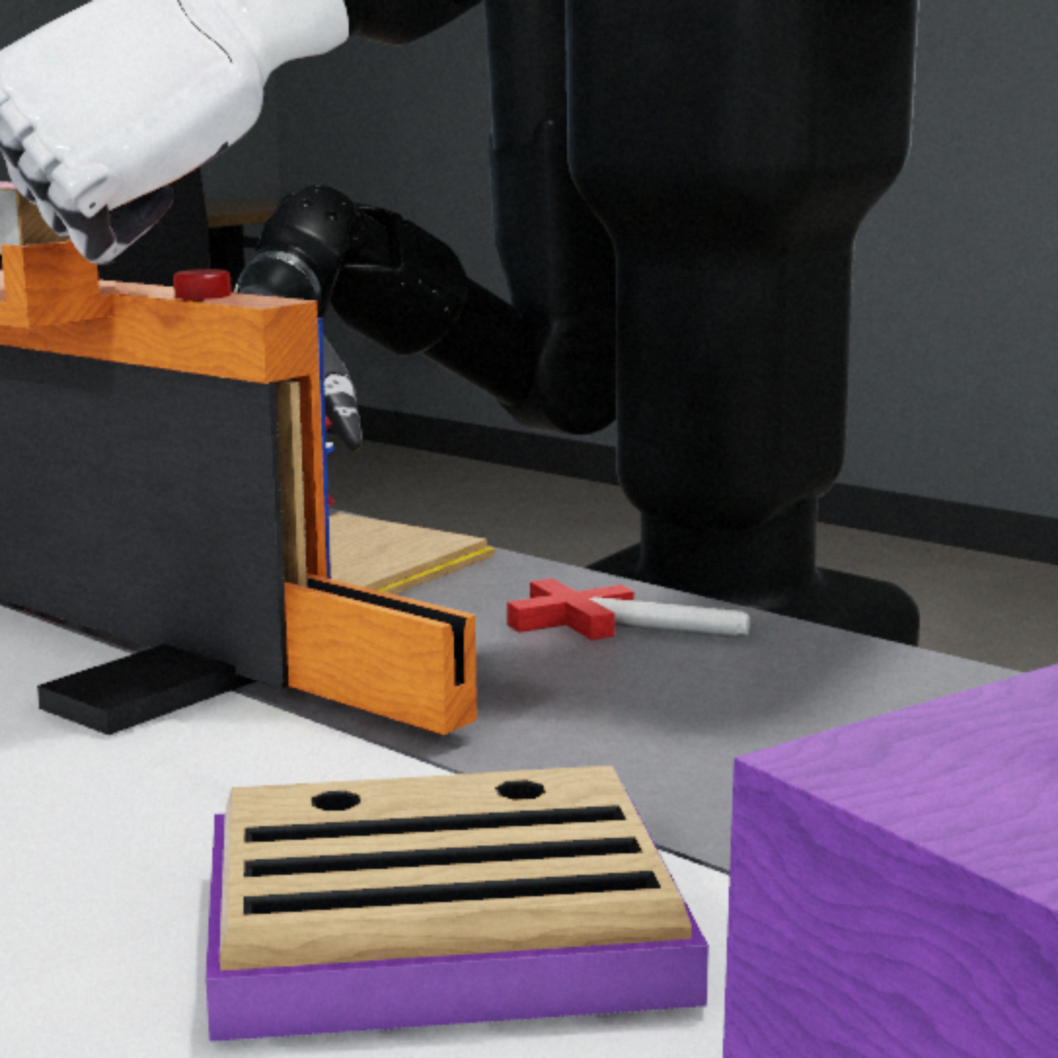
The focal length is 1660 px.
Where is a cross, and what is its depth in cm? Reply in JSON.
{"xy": [610, 604], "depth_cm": 80.3}
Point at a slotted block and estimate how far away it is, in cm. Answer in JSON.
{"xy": [484, 856], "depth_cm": 49.8}
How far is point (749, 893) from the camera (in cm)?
38.2
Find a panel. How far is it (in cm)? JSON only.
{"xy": [113, 408], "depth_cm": 74.4}
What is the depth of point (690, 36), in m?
0.993
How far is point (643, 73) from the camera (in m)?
1.022
